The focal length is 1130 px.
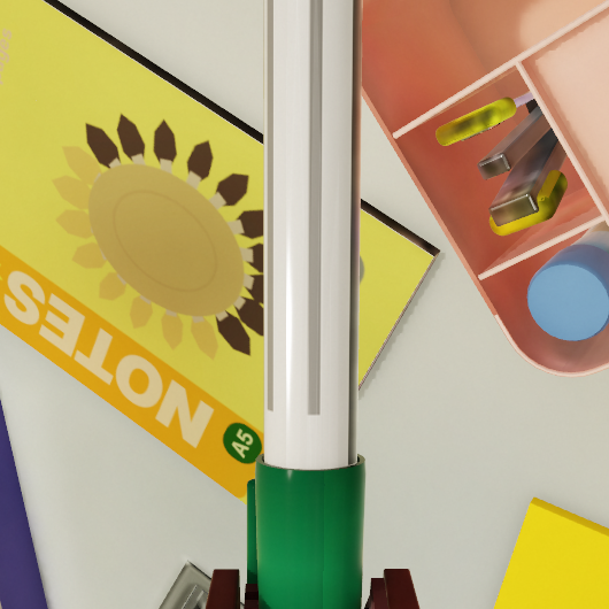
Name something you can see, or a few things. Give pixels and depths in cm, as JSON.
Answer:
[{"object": "green-capped marker", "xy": [326, 277], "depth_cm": 15.4}, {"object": "yellow notebook", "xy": [120, 195], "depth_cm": 52.2}]

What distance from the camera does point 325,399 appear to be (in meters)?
0.155

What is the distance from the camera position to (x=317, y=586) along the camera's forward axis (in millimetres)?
156

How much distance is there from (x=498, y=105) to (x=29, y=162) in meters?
0.277

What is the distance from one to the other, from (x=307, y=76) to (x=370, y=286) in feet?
1.077

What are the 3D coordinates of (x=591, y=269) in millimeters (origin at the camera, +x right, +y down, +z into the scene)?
(89, -11, 352)

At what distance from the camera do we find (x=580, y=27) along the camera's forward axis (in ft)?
1.053

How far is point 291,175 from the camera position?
0.153 metres

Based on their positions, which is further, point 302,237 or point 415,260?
point 415,260

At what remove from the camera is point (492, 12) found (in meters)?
0.418

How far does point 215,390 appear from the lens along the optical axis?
53.9 centimetres

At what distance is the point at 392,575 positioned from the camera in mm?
165

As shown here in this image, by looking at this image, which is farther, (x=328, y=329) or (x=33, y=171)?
(x=33, y=171)

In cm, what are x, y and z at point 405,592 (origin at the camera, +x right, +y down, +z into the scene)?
(1.5, 4.2, 16.1)

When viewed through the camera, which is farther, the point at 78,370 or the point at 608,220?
the point at 78,370

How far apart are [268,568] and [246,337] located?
0.361 meters

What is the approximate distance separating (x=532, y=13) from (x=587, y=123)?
96 millimetres

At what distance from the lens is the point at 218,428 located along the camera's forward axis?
1.796ft
